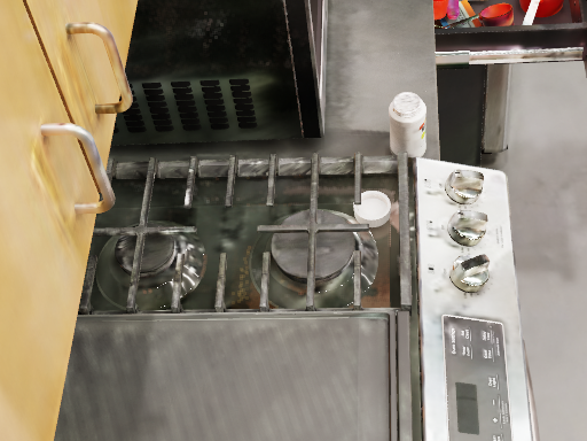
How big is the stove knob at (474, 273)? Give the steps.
Actual size ≈ 5.1 cm
Endpoints: (449, 273), (489, 273)
Size in pixels = 489 − 449 = 40 px
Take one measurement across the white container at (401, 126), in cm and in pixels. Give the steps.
Actual size ≈ 5.0 cm
Endpoints: (389, 126), (425, 126)
Size in pixels = 425 − 389 = 36 px
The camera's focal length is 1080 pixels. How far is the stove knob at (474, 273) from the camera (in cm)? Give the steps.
Depth = focal length × actual size / size in pixels = 1080 × 5.1 / 40 = 137.7 cm
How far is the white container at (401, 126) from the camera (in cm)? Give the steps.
Depth = focal length × actual size / size in pixels = 1080 × 5.0 / 36 = 150.0 cm
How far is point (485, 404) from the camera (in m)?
1.283
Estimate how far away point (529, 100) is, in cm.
276.8
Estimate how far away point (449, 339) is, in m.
1.327
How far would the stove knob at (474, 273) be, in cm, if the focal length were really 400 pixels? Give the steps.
Depth = focal length × actual size / size in pixels = 400 × 5.1 / 40 = 51.0 cm
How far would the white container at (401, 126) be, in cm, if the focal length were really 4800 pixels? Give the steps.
Depth = focal length × actual size / size in pixels = 4800 × 5.0 / 36 = 666.7 cm
